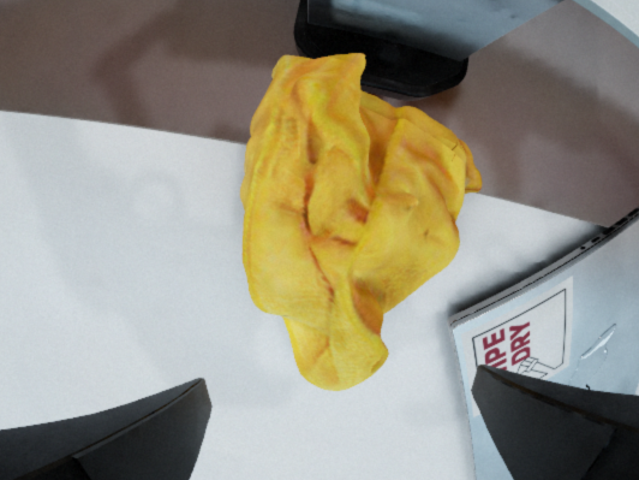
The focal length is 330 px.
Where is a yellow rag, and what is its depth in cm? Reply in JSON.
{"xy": [335, 203], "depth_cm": 12.5}
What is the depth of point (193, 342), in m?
0.196
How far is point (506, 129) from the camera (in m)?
0.909
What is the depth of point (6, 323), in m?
0.197
